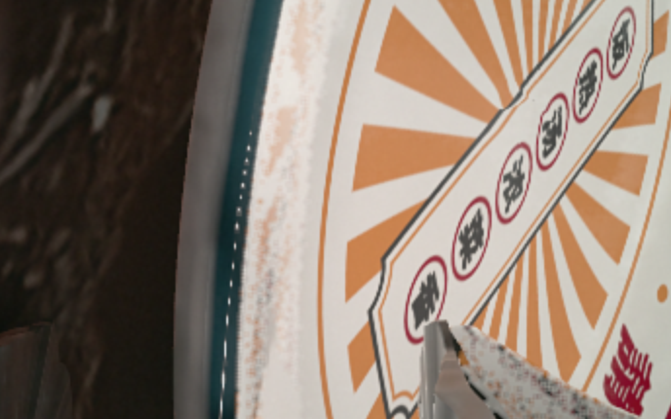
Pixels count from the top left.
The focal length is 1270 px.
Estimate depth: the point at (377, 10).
13 centimeters
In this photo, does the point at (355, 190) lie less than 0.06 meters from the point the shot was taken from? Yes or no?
no
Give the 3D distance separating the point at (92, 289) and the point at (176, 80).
2 centimeters
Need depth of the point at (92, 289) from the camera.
11 centimeters
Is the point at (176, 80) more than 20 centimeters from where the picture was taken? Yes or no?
no
